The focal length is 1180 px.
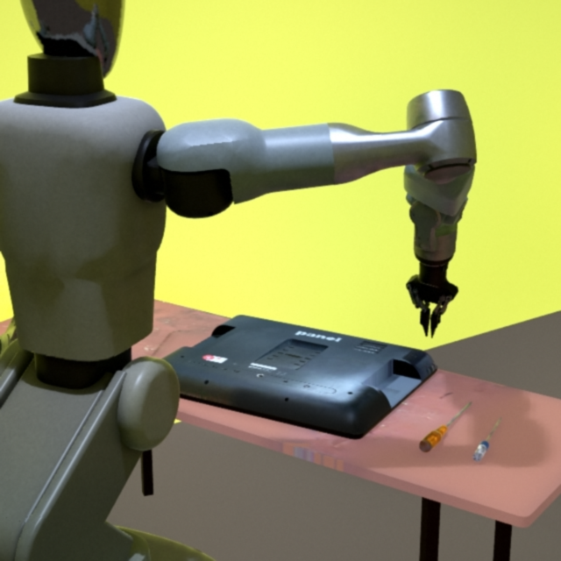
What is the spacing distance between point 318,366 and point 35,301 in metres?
0.616

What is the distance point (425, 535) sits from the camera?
75.06 inches

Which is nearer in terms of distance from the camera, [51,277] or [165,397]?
[51,277]

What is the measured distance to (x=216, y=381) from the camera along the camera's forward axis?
2.108 meters

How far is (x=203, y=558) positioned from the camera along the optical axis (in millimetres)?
2002

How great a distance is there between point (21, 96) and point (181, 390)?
2.198ft

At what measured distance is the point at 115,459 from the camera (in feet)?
5.790

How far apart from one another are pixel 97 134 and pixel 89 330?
11.61 inches

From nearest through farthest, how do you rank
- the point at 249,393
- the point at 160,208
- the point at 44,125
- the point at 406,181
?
the point at 44,125 < the point at 160,208 < the point at 406,181 < the point at 249,393

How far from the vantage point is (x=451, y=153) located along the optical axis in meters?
1.622

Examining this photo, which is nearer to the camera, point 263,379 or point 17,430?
point 17,430

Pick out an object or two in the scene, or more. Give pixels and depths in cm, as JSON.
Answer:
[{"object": "orange handled screwdriver", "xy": [437, 433], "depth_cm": 195.0}, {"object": "black monitor", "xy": [256, 380], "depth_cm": 209.4}]

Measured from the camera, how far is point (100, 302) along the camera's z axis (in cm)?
170.6

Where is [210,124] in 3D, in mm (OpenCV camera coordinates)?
(-96, -214, 1620)

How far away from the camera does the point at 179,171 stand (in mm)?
1613

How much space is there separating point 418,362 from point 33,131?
2.953 ft

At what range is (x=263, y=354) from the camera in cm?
221.1

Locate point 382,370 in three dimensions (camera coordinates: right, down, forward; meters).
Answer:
(0.187, 0.164, 2.158)
